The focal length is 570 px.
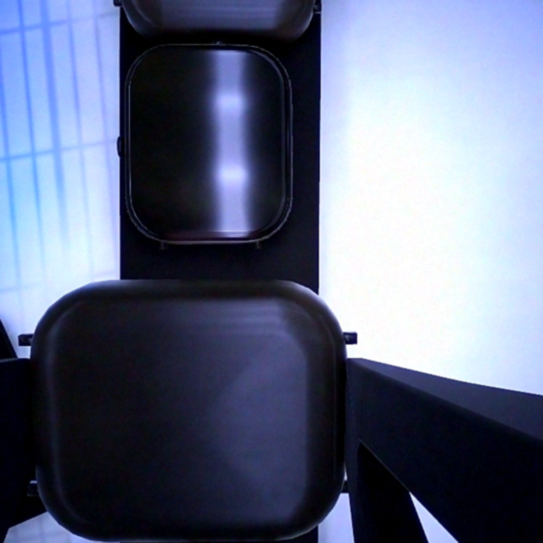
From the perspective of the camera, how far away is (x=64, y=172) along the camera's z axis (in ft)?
0.502

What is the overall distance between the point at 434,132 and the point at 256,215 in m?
0.055

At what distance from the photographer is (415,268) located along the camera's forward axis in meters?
0.155

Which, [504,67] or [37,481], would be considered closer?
[37,481]

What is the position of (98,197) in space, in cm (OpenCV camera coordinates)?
(-4.6, -2.0, 15.3)

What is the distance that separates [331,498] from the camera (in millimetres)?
87

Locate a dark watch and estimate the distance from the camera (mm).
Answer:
(221, 105), 138 mm

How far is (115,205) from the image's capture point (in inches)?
6.03

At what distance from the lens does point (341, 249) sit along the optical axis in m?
0.155

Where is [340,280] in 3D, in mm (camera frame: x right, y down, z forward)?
(19, 2, 155)

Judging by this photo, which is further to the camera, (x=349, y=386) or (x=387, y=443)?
(x=349, y=386)

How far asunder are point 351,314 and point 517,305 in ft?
0.147

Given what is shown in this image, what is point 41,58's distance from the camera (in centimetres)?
15.3

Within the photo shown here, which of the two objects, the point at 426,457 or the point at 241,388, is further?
the point at 241,388

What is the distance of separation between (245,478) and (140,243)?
0.081m

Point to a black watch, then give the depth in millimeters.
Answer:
[255, 414], 84 millimeters

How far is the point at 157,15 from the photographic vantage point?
0.451ft

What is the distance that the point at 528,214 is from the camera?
15.5 centimetres

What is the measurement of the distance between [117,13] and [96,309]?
0.103m
